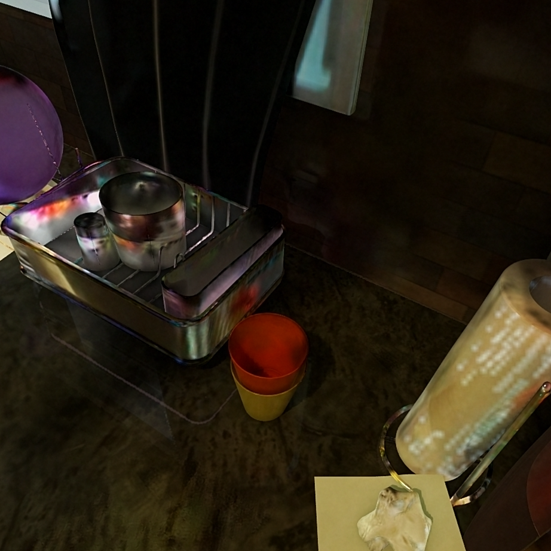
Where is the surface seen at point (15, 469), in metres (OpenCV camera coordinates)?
(-0.283, 0.211, 0.530)

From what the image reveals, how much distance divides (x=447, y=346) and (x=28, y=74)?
0.909 m

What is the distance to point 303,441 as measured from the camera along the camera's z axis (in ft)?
1.855

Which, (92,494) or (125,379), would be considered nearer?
(92,494)

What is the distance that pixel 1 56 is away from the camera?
3.151ft

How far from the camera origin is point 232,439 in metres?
0.564

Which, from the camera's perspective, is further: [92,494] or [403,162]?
[403,162]

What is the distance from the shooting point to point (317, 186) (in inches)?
27.99

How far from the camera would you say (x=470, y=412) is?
16.44 inches

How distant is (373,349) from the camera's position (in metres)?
0.667

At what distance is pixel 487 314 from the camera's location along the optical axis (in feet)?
1.208

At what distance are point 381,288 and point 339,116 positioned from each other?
0.891 ft

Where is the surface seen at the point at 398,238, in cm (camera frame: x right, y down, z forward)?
(17.3, -5.3, 68.4)

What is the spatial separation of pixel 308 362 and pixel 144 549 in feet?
0.941

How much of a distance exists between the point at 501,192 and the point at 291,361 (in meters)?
0.315

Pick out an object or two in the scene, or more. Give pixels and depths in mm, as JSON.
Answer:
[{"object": "crumpled tissue", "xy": [385, 527], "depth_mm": 477}, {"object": "pot", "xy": [135, 228], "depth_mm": 631}, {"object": "paper towel holder", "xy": [515, 425], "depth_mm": 384}, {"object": "orange cup", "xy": [263, 338], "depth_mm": 568}]

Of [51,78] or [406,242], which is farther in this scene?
[51,78]

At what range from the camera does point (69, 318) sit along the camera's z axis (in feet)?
2.247
